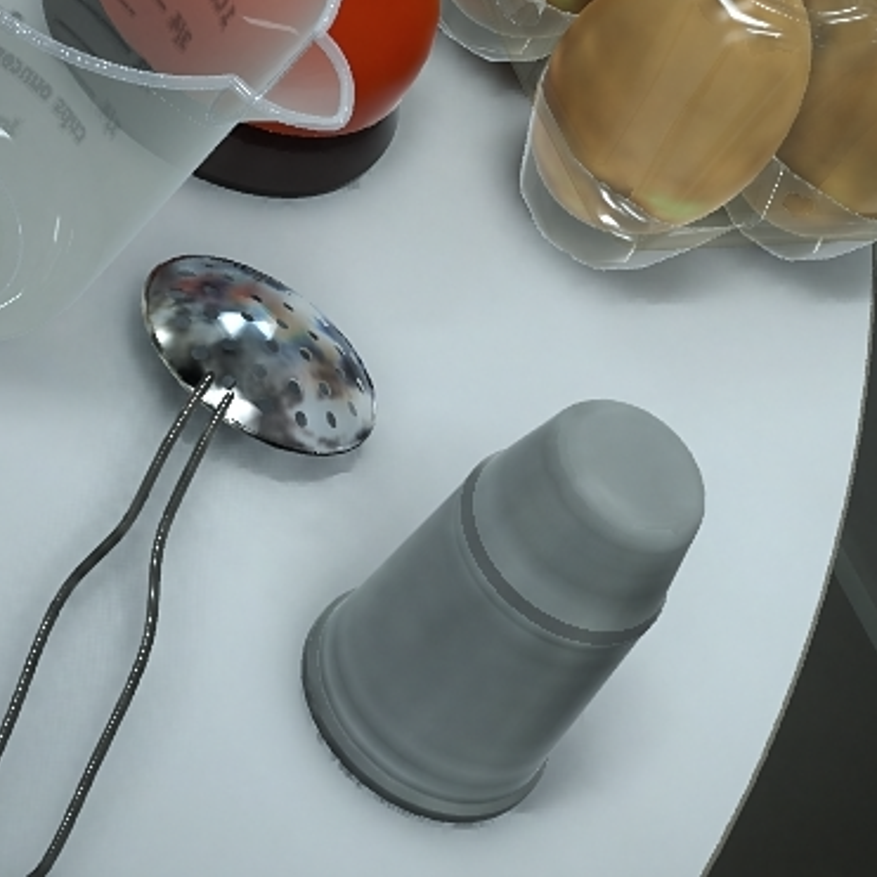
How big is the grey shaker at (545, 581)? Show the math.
True size ≈ 7.9 cm
Edge pixels: (352, 775), (685, 442)
Size in pixels = √((685 - 352)² + (775 - 442)²) = 471 px
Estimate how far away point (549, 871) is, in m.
0.659
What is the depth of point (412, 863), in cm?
64.5
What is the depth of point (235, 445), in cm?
68.1
